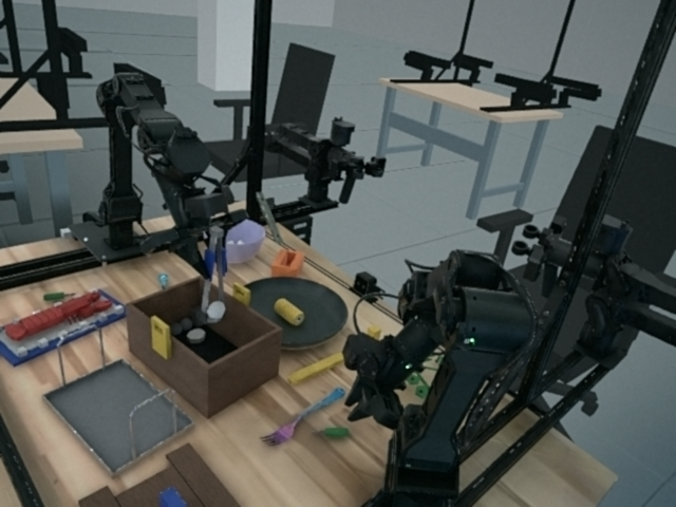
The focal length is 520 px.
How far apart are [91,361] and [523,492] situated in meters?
0.756

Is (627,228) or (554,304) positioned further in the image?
(627,228)

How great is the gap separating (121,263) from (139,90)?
0.464 metres

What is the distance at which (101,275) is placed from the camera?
3.878ft

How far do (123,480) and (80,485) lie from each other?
54 mm

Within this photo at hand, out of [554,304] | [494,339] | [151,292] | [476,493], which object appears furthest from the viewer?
[151,292]

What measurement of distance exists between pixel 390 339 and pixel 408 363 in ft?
0.153

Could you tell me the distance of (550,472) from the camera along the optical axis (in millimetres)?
836

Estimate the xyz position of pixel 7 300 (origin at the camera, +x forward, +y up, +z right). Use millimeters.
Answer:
(1057, -95, -670)

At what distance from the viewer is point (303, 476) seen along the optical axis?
77.1 cm

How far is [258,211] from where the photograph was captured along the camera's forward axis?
4.856 ft

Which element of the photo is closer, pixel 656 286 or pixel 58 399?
pixel 58 399

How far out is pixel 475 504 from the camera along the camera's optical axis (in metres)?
0.765

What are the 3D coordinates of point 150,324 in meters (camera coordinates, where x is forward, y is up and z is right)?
(0.877, -0.120, -0.316)

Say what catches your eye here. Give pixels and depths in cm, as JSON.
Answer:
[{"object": "lobster tail shell", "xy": [34, 323], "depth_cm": 94.6}, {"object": "grey rectangular tray", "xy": [116, 435], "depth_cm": 79.0}, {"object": "box", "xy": [163, 331], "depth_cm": 83.4}]

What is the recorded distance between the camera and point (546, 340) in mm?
880

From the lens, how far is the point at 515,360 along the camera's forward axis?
1.617 feet

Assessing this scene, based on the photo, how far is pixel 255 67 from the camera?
127.7 cm
